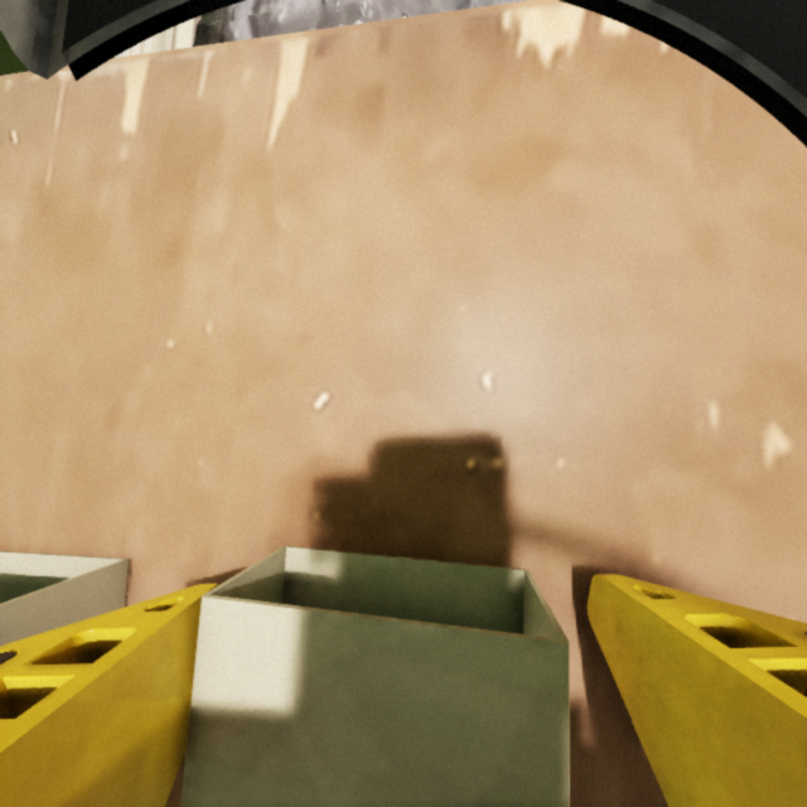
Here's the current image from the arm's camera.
Is the target, the spot at pixel (498, 627), left or right of where the fingers are?
=> right
how far the spot at pixel (373, 613) from gripper fingers
=> 23 millimeters
Before approaching the spot at pixel (438, 598), how far must I move horizontally and vertically to be lined up?
=> right by 9 millimeters / down by 12 millimeters
